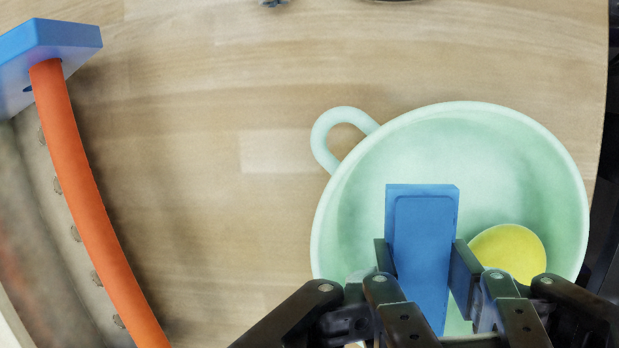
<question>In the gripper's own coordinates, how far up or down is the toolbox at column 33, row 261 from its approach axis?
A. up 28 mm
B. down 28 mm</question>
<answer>B</answer>
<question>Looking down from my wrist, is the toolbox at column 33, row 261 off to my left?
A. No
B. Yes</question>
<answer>B</answer>
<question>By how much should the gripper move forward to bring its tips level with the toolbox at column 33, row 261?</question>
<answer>31 mm</answer>
